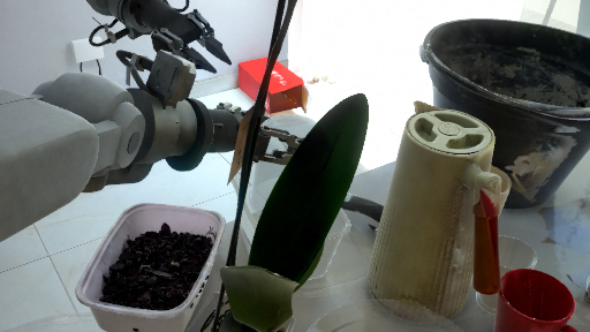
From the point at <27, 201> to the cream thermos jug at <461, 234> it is 495 mm.
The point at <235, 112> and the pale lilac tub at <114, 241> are 248 mm apart.
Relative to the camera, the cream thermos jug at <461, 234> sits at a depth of 722 mm.
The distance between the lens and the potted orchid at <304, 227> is 631 mm.
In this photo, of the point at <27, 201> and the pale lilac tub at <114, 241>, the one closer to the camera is the point at <27, 201>.
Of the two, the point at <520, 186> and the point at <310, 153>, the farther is the point at <520, 186>.
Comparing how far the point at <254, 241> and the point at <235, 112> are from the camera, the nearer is the point at <254, 241>.
